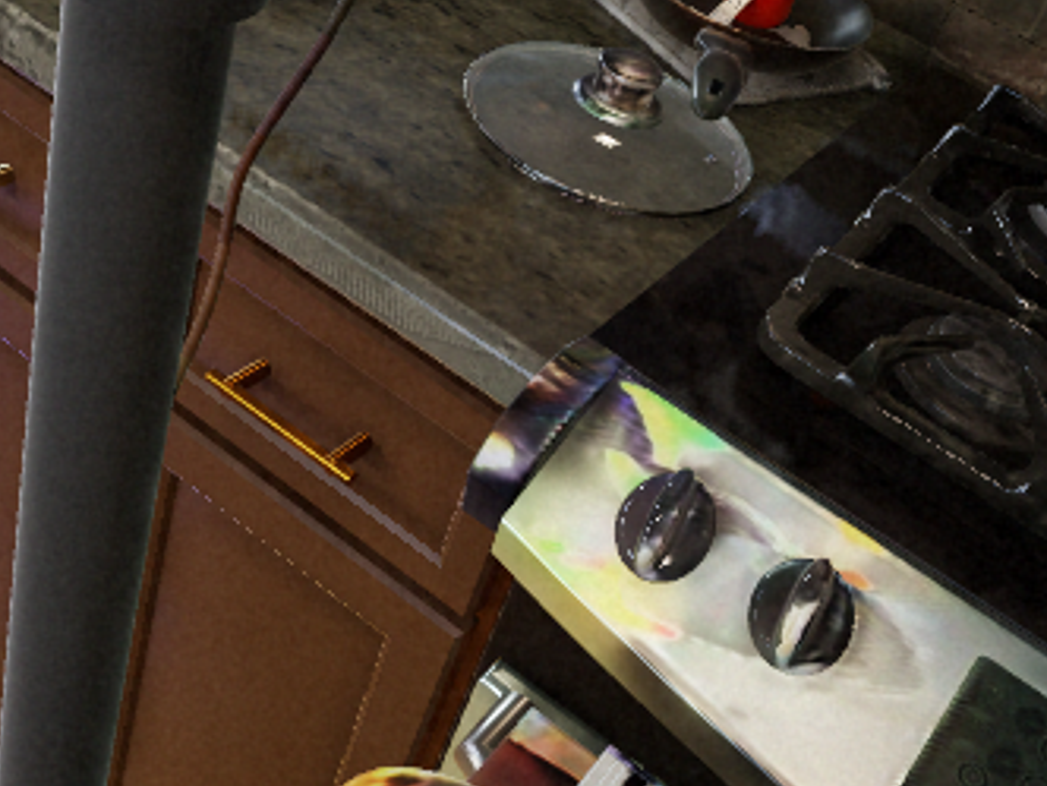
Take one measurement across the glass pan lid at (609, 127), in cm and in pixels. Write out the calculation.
Physical size ≈ 19.2 cm
Edges: (474, 60), (744, 194)
Apparent size = √((744 − 474)² + (194 − 60)²) = 301 px
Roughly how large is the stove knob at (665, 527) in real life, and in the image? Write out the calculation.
Physical size ≈ 5.2 cm
Edges: (665, 473), (665, 583)
Apparent size = 583 − 473 = 110 px
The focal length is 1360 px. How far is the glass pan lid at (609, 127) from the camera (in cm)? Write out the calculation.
Distance from the camera = focal length × physical size ÷ apparent size = 1360 × 19.2 ÷ 301 = 86.8 cm
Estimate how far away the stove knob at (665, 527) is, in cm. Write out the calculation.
Distance from the camera = focal length × physical size ÷ apparent size = 1360 × 5.2 ÷ 110 = 64.3 cm
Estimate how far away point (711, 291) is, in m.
0.77
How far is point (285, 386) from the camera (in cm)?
80.5
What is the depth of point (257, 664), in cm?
93.6
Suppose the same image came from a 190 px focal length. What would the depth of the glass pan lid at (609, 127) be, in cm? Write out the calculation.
Distance from the camera = focal length × physical size ÷ apparent size = 190 × 19.2 ÷ 301 = 12.1 cm
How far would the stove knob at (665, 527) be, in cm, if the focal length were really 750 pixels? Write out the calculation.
Distance from the camera = focal length × physical size ÷ apparent size = 750 × 5.2 ÷ 110 = 35.5 cm
